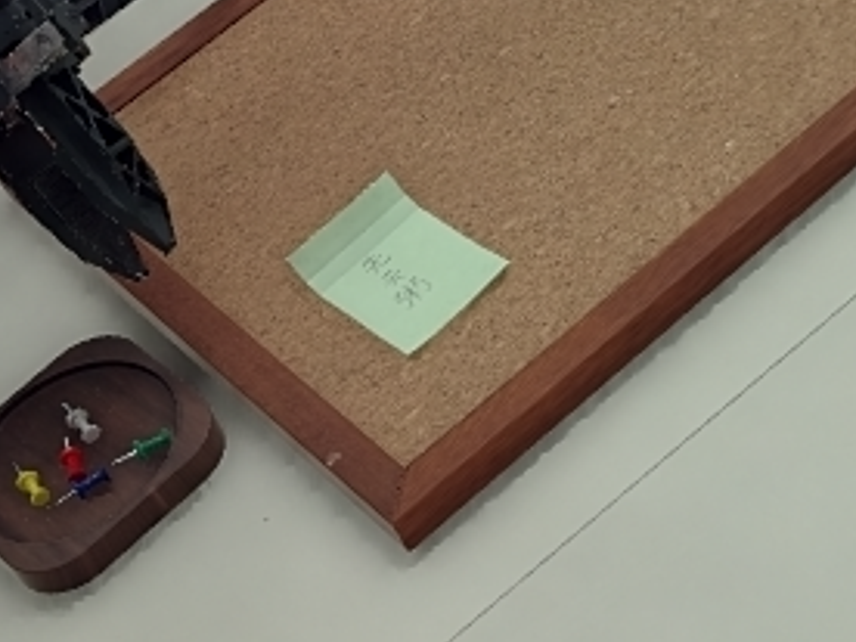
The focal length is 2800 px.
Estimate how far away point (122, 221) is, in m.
1.00
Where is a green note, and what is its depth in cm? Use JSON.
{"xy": [392, 246], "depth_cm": 105.1}
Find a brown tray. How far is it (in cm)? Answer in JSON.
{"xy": [17, 432], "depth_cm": 104.3}
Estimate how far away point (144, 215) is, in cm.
100.6
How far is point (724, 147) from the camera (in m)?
1.04
